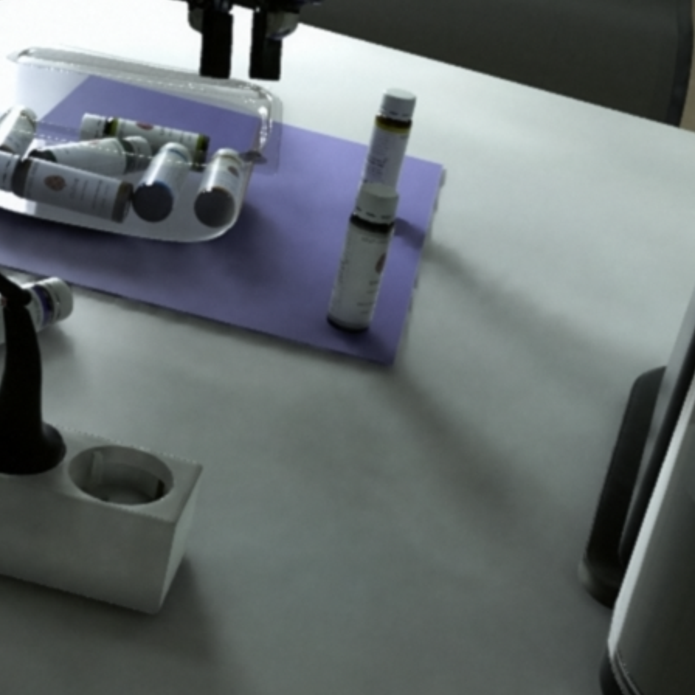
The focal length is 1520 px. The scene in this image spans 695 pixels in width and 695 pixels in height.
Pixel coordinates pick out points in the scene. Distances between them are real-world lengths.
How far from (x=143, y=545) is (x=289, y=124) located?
0.57 metres

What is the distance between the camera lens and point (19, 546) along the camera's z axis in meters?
0.56

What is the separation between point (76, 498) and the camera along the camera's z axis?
550 mm

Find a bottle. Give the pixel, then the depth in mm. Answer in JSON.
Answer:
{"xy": [359, 259], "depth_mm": 779}

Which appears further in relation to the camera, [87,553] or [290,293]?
[290,293]

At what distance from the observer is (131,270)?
2.666 ft

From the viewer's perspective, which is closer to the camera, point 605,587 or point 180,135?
point 605,587

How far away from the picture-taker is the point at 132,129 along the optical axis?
36.56 inches

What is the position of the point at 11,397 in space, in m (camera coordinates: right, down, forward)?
(-0.120, 0.018, 0.553)

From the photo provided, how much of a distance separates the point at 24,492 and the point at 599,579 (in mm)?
237

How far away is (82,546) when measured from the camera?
55.8 cm

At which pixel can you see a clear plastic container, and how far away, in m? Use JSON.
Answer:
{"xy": [121, 191], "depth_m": 0.829}

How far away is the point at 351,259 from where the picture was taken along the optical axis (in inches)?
30.76

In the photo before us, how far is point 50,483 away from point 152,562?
0.05 metres

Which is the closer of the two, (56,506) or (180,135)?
(56,506)

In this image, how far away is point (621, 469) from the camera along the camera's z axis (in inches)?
28.13

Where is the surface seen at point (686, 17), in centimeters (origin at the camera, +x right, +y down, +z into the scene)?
(35.9, -34.9, 158.7)

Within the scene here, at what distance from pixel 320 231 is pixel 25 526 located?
0.40 metres

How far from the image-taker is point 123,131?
3.042 feet
